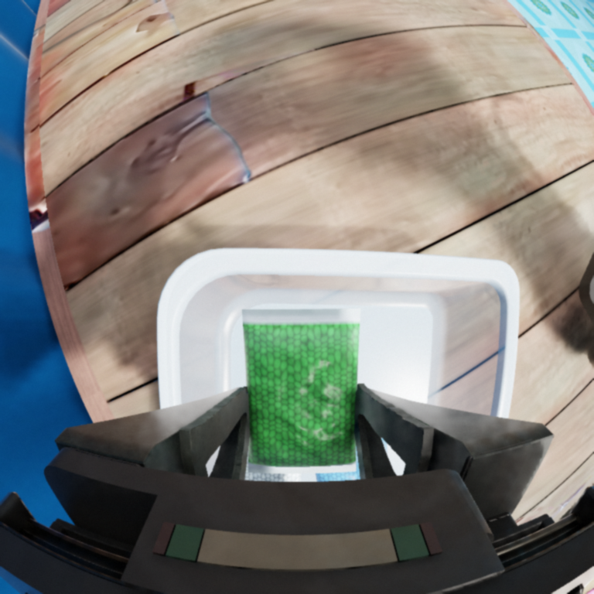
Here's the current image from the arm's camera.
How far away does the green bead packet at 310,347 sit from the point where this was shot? That's 109 millimeters.
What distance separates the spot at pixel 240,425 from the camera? The depth is 105 millimeters.
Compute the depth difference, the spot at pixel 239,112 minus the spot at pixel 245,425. Roughly 68 millimeters.
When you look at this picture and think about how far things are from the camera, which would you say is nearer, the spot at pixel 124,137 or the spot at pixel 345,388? It looks like the spot at pixel 345,388 is nearer.
